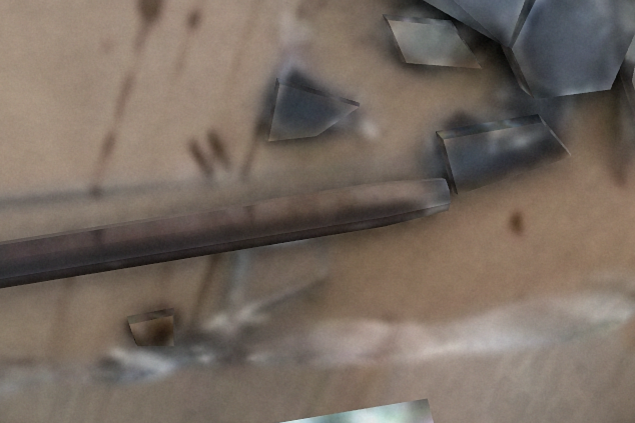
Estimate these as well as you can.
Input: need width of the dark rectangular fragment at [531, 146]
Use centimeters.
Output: 2.0 cm.
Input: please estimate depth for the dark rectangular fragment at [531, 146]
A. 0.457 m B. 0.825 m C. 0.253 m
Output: C
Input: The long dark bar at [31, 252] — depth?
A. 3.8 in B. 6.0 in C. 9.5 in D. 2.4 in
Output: C
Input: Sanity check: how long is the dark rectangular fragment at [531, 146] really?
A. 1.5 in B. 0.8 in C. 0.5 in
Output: A
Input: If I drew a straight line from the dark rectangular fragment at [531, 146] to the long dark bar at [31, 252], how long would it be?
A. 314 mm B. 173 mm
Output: B
